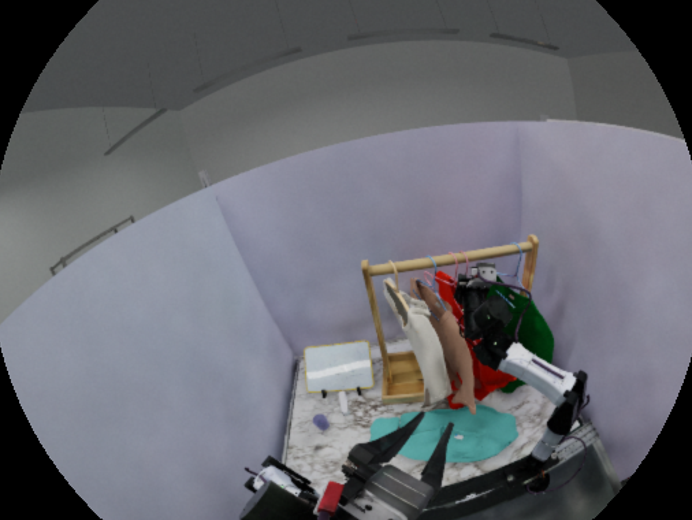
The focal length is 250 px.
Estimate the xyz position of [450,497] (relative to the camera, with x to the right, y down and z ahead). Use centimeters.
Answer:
(32.3, 73.8, 46.2)

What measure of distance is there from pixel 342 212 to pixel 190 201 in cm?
54.2

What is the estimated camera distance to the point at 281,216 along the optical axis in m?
0.893

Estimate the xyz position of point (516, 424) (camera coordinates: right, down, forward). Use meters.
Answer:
(0.608, 0.592, 0.594)

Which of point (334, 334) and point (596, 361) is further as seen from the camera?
point (334, 334)

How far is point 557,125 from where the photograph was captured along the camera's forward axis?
19.75 inches

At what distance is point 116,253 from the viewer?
387mm

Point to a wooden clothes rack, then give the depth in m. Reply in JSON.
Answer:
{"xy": [398, 370], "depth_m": 0.991}

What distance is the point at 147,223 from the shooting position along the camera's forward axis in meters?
0.496

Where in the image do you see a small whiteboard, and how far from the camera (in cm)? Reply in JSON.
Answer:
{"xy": [352, 370], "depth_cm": 98.0}

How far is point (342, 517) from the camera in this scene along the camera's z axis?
0.451 ft

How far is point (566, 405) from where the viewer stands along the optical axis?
274 millimetres

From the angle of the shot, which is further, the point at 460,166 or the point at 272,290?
the point at 272,290

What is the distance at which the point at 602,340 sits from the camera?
1.502 ft

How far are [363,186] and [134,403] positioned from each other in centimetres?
91.9

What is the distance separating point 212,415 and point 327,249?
0.710m

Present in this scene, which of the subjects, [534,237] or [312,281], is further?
[312,281]

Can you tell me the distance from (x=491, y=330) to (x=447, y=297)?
0.387 meters

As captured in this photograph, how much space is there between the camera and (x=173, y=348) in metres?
0.495
